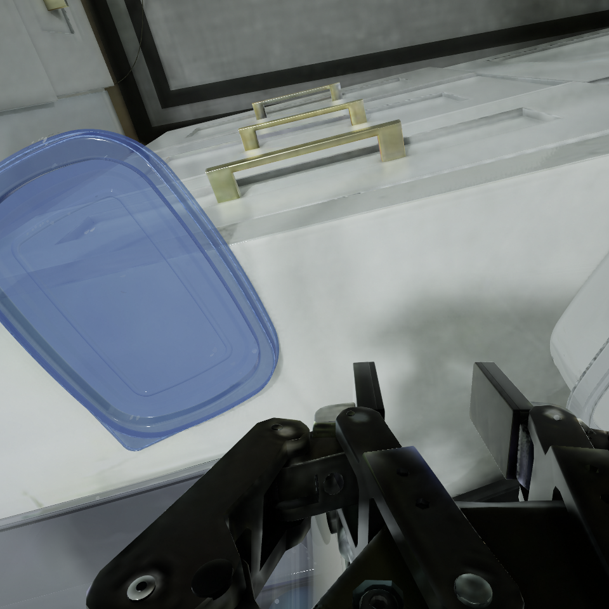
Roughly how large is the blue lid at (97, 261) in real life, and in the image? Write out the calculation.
Real span ≈ 15.7 cm
Edge pixels: (12, 154), (220, 414)
Span in pixels = √((220 - 12)² + (414 - 154)²) = 333 px
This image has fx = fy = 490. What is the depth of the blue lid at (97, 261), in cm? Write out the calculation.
Distance from the camera = focal length × real span / span in pixels = 490 × 15.7 / 333 = 23.1 cm
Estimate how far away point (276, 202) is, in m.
0.315
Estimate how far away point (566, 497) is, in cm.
9.0
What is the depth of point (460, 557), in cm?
7.2
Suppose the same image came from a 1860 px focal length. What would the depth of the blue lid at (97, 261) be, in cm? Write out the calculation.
Distance from the camera = focal length × real span / span in pixels = 1860 × 15.7 / 333 = 87.7 cm
